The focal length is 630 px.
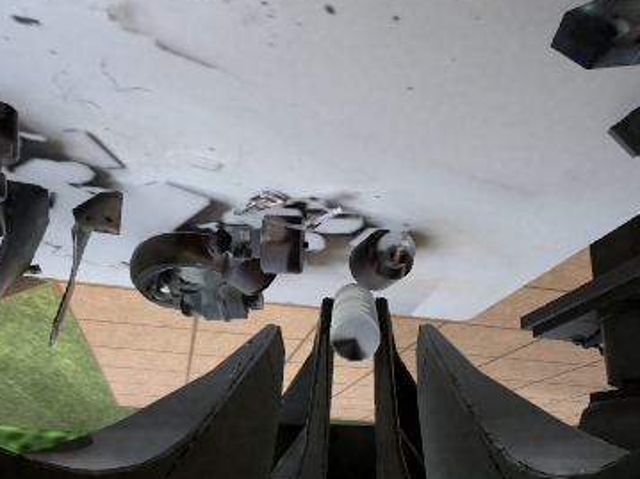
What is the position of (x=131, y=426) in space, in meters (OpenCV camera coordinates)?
(-0.025, 0.025, 0.083)

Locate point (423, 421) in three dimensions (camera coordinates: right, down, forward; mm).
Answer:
(22, 39, 131)

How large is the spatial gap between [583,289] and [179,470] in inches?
19.41

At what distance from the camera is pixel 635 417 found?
1.401 ft

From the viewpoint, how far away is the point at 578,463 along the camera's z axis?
2.38 inches

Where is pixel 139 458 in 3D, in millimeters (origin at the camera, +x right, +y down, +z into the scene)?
(-19, 23, 67)

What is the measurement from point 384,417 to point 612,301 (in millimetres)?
372

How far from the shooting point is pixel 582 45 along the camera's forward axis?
0.697 feet

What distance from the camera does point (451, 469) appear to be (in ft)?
0.32

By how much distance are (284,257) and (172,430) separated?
1.025 feet

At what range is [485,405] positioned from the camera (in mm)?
88

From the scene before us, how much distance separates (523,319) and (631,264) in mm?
158

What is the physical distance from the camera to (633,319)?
0.47 m

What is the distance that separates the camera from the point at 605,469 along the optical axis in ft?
0.13

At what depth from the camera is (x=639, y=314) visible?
46.8cm

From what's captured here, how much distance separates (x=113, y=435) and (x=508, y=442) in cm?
4.8

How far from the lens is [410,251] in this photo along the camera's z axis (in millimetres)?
411
